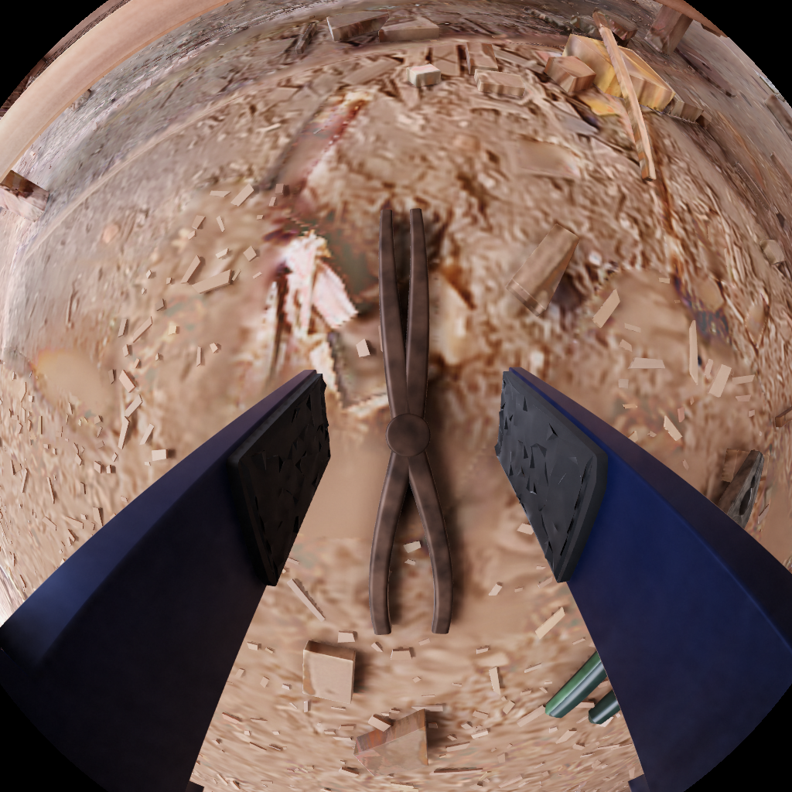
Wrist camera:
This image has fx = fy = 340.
| the wood offcut at column 525, row 285 offset from fingertips | 44 millimetres right, 38 millimetres up, 40 millimetres forward. |
| tool tip to the wood splinter at column 629, row 100 along axis | 77 millimetres. |
| Euclidean distance to the dark pliers at column 409, row 377 from fingertips | 29 millimetres. |
